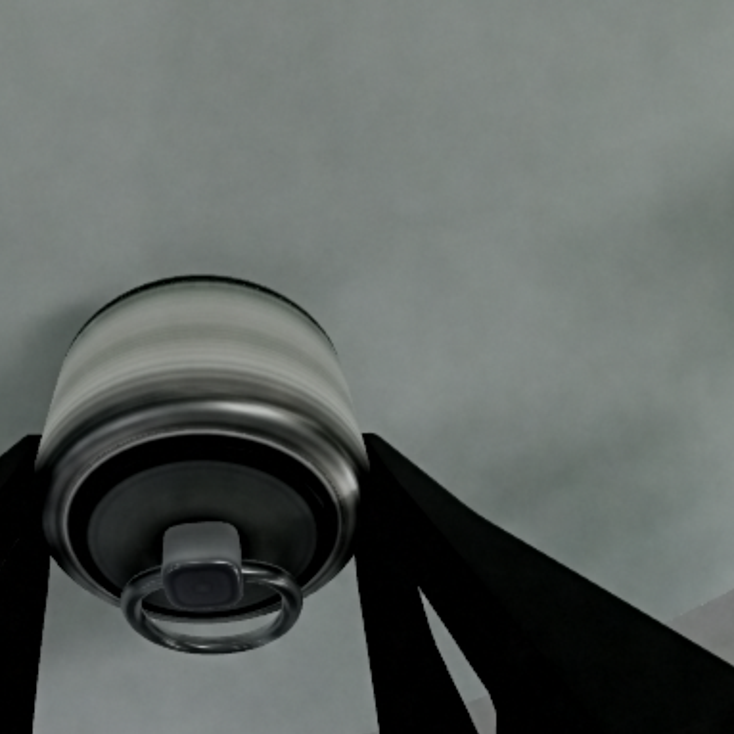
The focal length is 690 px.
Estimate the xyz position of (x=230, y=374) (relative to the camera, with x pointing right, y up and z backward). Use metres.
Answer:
(-0.017, -0.001, -0.085)

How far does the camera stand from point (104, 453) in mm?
82

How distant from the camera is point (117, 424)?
81mm

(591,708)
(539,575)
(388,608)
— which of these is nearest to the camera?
(591,708)

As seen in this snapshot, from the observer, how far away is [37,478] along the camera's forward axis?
0.086 m

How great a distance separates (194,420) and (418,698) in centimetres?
5.2

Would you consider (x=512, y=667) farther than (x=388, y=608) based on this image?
No

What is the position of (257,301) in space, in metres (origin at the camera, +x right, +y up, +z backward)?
(-0.016, 0.010, -0.103)

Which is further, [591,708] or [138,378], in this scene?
[138,378]

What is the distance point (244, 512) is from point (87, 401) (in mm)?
26

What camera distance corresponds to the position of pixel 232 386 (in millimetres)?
84

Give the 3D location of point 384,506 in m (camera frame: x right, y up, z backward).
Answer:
(0.003, -0.020, -0.097)

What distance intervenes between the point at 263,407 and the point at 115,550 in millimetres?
31

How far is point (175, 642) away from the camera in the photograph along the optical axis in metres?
0.105

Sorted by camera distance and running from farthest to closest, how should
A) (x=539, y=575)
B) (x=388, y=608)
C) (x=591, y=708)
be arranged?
(x=388, y=608), (x=539, y=575), (x=591, y=708)

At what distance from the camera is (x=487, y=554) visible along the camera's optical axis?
0.073 m

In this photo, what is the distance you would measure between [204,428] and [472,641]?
0.134ft

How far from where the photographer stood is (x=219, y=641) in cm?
11.0

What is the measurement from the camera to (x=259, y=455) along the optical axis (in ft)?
0.280

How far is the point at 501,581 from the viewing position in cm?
6.7

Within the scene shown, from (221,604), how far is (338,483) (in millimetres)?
23
